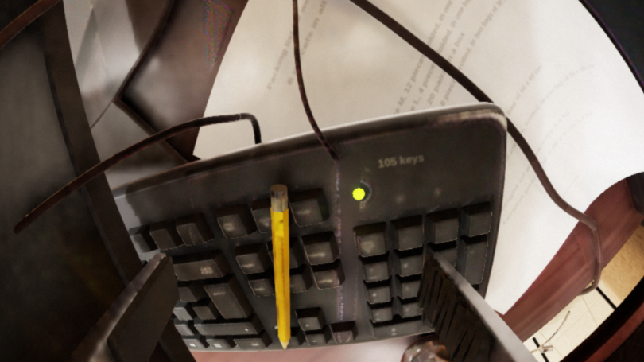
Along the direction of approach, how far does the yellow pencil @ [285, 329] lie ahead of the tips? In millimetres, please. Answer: Approx. 47 mm.
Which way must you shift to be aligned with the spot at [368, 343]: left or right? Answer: I'd say right.
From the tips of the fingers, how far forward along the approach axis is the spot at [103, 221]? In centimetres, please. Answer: Approx. 1.8 cm.
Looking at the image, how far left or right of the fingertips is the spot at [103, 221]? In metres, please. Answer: 0.089 m left, roughly.
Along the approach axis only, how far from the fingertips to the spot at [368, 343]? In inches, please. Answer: That'd be 3.3 in.
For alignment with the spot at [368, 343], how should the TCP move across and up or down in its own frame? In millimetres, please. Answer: Move the gripper 63 mm right and 121 mm down.
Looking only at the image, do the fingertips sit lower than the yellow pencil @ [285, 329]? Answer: No.
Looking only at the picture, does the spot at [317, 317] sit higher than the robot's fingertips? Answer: No.
